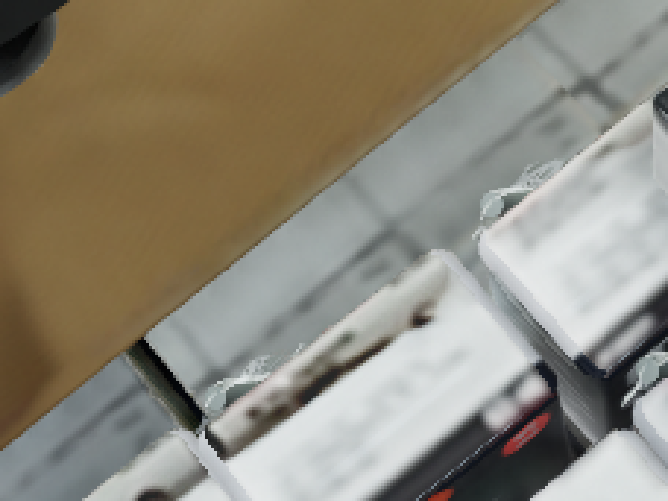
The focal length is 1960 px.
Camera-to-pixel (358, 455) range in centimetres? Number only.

29.9

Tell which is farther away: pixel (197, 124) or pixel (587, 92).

pixel (587, 92)

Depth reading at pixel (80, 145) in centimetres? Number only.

37.4

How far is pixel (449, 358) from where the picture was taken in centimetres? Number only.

30.1

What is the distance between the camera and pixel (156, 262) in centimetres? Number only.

38.0

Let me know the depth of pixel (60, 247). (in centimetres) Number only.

37.6

